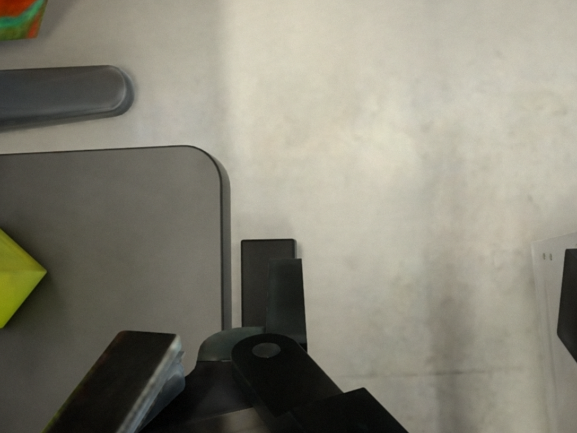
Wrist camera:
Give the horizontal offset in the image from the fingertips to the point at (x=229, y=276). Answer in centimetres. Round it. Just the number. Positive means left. 5
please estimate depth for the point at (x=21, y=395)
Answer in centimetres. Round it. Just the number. 31
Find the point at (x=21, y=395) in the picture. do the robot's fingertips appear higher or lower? higher
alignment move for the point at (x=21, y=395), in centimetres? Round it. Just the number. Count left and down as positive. 13, 10
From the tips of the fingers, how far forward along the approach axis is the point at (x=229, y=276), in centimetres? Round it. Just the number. 13
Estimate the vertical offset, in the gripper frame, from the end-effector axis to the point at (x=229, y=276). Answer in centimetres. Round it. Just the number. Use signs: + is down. 5
